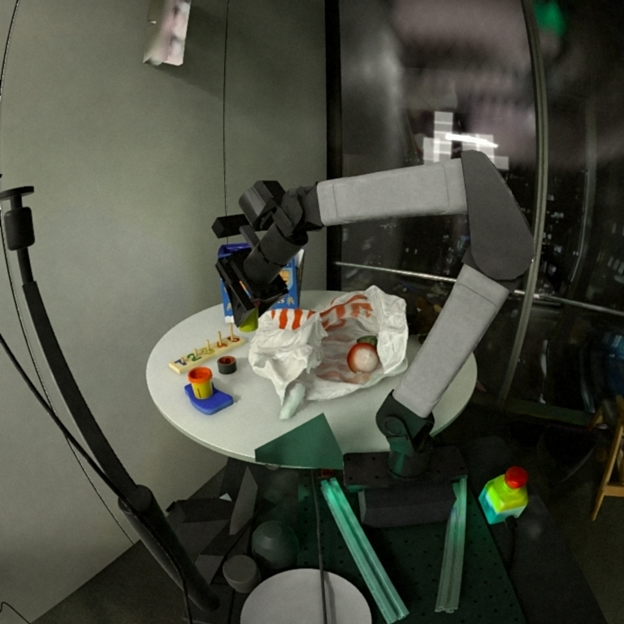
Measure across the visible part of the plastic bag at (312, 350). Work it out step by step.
Actual span ≈ 32.5 cm
Edges: (256, 373), (406, 314)
Span in the image = √((406 − 256)² + (373 − 314)²) = 161 px
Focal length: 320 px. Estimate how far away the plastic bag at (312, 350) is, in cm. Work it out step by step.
Depth = focal length × actual span ÷ span in the image = 320 × 32.5 ÷ 161 = 64.6 cm
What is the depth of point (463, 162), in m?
0.253
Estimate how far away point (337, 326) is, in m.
0.960
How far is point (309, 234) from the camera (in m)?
2.124
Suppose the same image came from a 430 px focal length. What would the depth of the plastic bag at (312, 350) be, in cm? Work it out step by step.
Depth = focal length × actual span ÷ span in the image = 430 × 32.5 ÷ 161 = 86.8 cm
